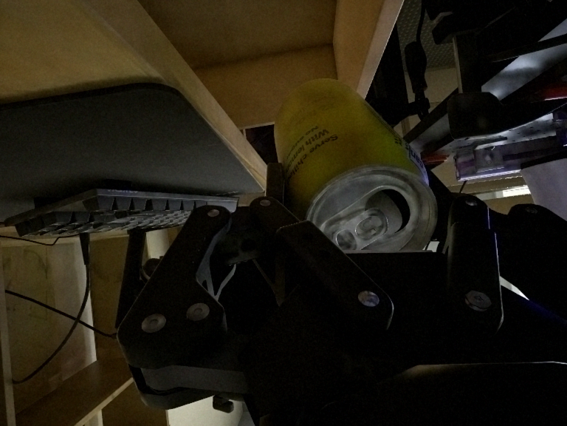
- the depth at the point at (404, 336)?
- ~7.4 cm.
- What's the straight distance from the point at (133, 385) over to the point at (229, 268)?
- ~139.5 cm.
- How far back from the lens is the point at (292, 328)?
- ~7.7 cm.
- For this image, is the point at (133, 385) less than 53 cm away from the camera? (Y/N)
- N.
- How far does the point at (304, 305) lie from the point of view of this shot?
- ~8.3 cm.
- At what distance from the camera does the point at (283, 242) appear?
- ~9.8 cm.
- Can you tell how far the point at (422, 184) is from the camera?
- ~12.0 cm.
- How far is the point at (283, 242) from the point at (404, 336)?
- ~4.1 cm.
